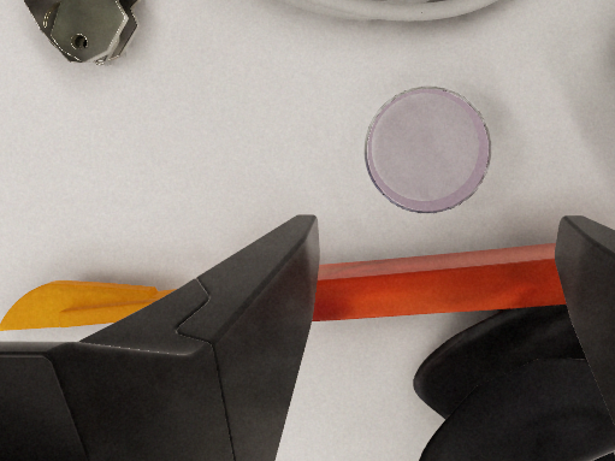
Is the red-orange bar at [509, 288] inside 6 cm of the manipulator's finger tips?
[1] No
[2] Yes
[2] Yes
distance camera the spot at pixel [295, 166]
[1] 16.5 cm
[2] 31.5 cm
[1] 16.5 cm
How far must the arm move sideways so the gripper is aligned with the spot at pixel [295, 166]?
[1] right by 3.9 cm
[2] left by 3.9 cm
[2] left by 3.9 cm
